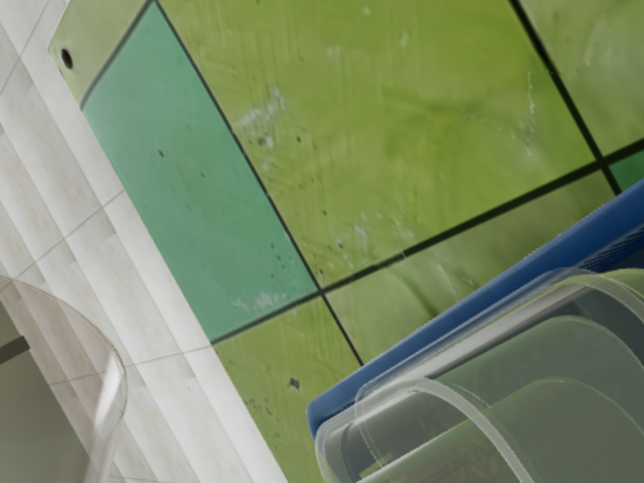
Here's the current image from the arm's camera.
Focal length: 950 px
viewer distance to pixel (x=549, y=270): 30.8 centimeters
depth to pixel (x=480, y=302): 34.3 centimeters
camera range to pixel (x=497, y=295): 33.4 centimeters
